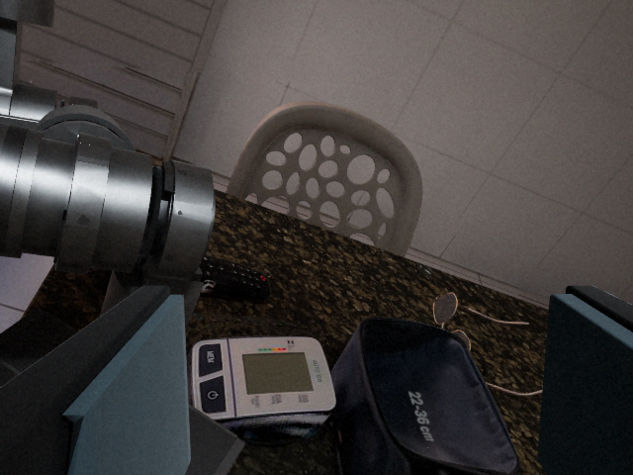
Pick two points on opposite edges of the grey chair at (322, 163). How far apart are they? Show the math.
True size ≈ 35.2 cm
Edge pixels: (249, 137), (422, 199)
Apparent size = √((422 - 249)² + (199 - 137)²) = 184 px
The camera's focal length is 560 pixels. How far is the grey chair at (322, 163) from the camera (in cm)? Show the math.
Depth = focal length · true size / apparent size = 560 · 35.2 / 184 = 107.1 cm
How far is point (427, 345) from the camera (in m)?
0.641
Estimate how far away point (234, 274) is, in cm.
64.3
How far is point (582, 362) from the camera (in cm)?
7.7
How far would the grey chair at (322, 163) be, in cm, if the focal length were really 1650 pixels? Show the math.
Depth = focal length · true size / apparent size = 1650 · 35.2 / 184 = 315.7 cm
